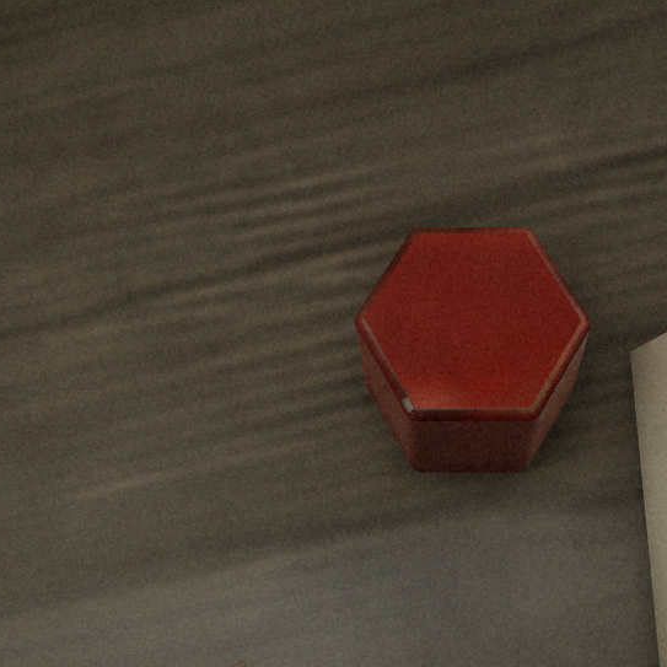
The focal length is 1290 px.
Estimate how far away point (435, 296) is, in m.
0.243
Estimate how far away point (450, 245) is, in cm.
24.7
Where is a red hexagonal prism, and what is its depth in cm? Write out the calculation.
Pixel: (473, 326)
Endpoints: (359, 350), (583, 350)
Span in pixels = 583 - 359 = 224 px
Real span ≈ 4.1 cm
Distance = focal length · real span / span in pixels = 1290 · 4.1 / 224 = 23.6 cm
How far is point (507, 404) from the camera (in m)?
0.234
